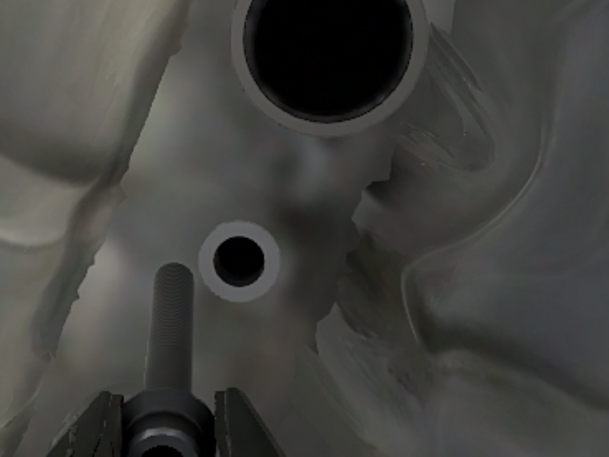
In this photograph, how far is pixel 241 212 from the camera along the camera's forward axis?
0.730ft

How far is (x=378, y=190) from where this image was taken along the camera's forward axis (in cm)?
21.8

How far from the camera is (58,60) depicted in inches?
7.63

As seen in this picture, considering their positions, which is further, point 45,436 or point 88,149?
point 45,436

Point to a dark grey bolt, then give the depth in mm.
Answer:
(151, 436), 134 mm

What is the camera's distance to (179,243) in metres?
0.22

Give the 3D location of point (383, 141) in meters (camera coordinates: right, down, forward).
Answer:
(0.013, -0.015, 0.220)

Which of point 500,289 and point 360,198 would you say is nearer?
point 500,289

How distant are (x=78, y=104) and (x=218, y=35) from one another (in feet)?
0.10

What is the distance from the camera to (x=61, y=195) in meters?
0.20

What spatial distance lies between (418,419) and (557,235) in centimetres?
3.5

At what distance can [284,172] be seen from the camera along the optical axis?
0.727 ft

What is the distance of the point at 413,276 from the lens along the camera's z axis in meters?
0.20

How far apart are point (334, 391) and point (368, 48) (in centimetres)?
10.1

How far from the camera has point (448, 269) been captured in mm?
199

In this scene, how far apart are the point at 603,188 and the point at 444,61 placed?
0.03 meters

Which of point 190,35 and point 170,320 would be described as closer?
point 170,320

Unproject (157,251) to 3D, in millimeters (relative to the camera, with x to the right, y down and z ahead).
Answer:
(-25, 4, 224)
